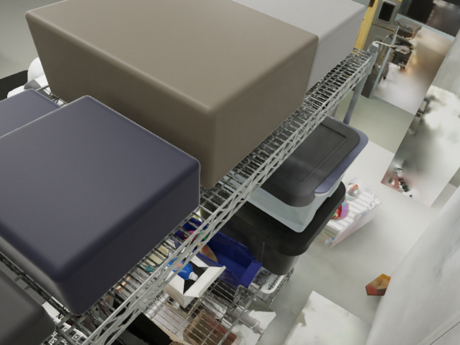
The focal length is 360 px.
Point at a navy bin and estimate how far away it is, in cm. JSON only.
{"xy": [49, 190], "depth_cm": 49.7}
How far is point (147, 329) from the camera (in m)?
1.084
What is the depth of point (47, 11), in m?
0.696
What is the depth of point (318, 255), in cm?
247.9
